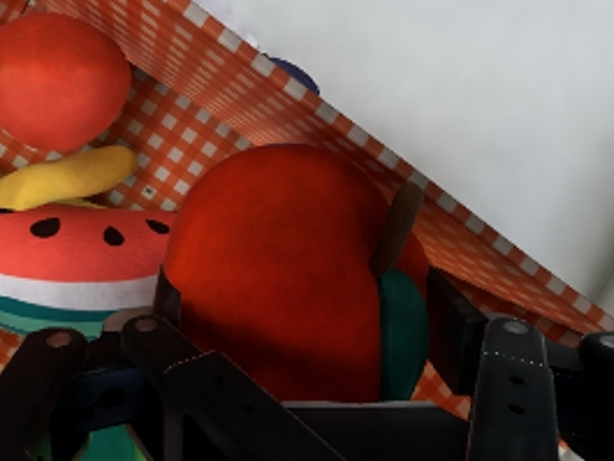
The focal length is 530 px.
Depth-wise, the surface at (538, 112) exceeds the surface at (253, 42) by 3.8 centimetres.
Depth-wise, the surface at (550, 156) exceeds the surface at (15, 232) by 10.4 centimetres.
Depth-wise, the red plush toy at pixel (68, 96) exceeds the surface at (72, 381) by 5.5 centimetres.
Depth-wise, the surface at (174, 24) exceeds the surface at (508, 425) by 4.1 centimetres.
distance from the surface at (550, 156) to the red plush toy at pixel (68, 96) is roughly 21.8 centimetres
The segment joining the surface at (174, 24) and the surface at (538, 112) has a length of 18.8 centimetres.
